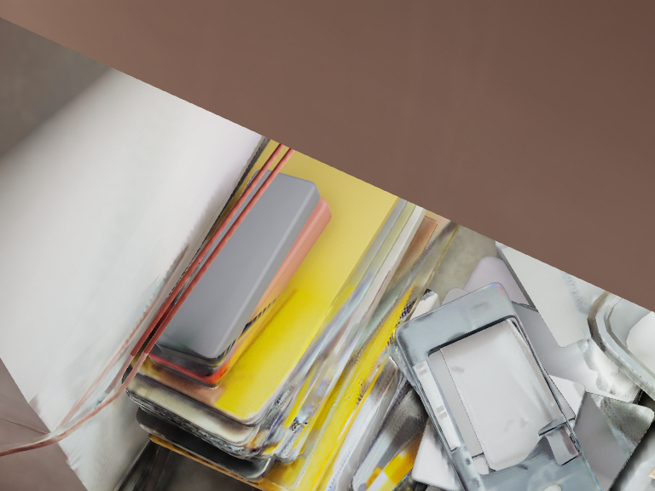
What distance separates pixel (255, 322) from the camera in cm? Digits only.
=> 105.2
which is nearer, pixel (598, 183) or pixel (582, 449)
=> pixel (598, 183)
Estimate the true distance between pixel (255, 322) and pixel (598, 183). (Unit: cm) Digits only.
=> 48.8
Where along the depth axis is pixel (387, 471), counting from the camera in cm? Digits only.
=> 111.2
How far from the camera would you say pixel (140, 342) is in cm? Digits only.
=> 98.1
